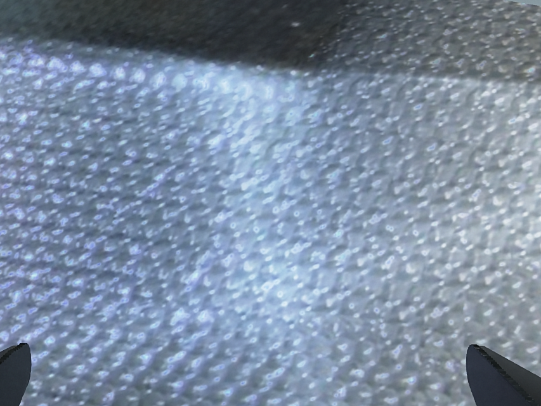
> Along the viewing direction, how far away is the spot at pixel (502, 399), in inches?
4.4 inches
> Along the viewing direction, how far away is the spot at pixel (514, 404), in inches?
4.2 inches
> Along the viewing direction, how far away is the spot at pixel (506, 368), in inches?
4.6 inches
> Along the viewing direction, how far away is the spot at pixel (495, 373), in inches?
4.5 inches
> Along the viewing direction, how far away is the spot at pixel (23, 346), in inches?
5.0 inches
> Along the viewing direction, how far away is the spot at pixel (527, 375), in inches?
4.4 inches
